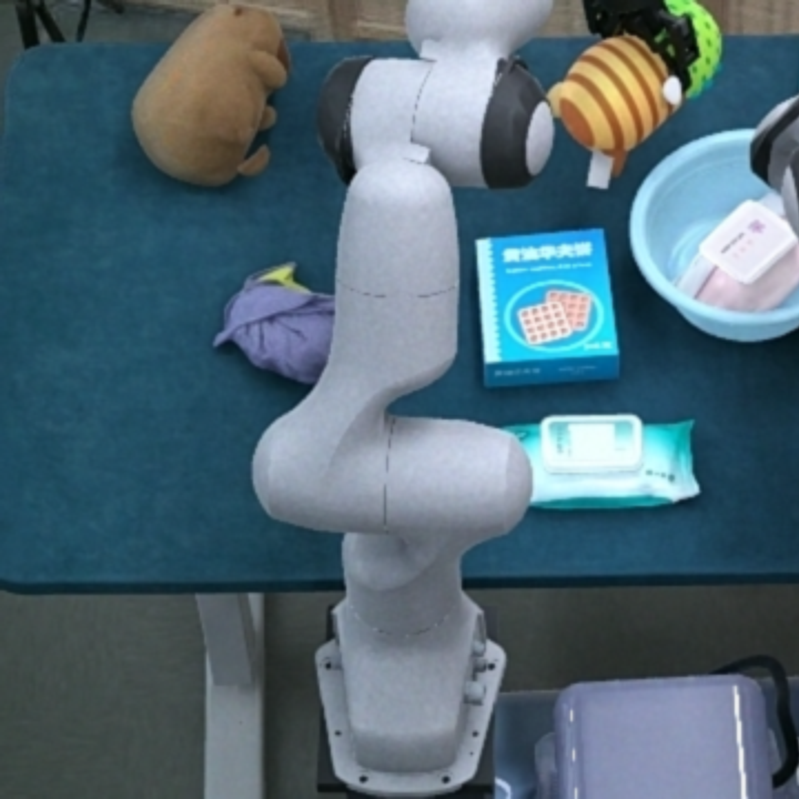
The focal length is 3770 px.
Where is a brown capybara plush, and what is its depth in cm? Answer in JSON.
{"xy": [198, 105], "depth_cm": 402.3}
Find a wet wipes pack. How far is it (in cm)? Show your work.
Pixel: (584, 451)
Endpoints: (599, 415), (599, 508)
Span in the image = 508 - 415 = 93 px
Real span: about 9.5 cm
Depth = focal length * real span / span in the image = 3770 * 9.5 / 93 = 385.1 cm
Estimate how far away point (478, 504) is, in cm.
342.1
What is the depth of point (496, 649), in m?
3.742
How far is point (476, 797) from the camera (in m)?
3.834
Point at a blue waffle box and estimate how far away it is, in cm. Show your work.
Pixel: (531, 331)
Endpoints: (481, 312), (612, 303)
Span in the image = sqrt((612 - 481)^2 + (312 - 303)^2) = 131 px
Real span: about 13.7 cm
Depth = focal length * real span / span in the image = 3770 * 13.7 / 131 = 394.3 cm
